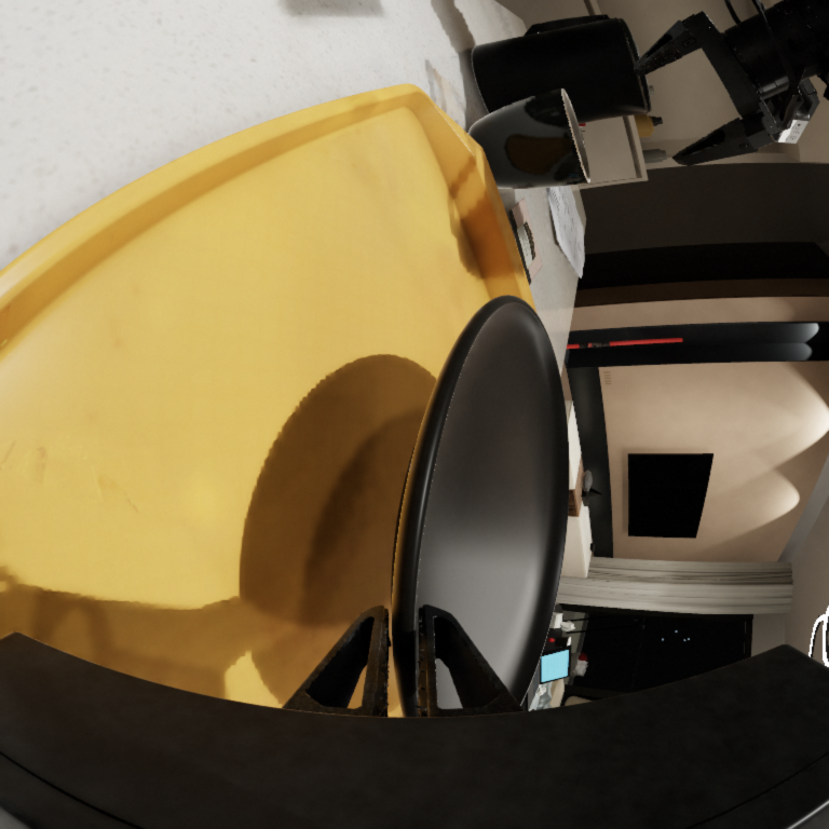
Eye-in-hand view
Judging by the wrist camera, the tool tip reaches alignment with the black mug by moving up.
Centering the tool tip on the black mug calls for a sideways translation of 3.8 inches right.
The approach-axis offset between the TCP and the black mug is 7.1 inches.
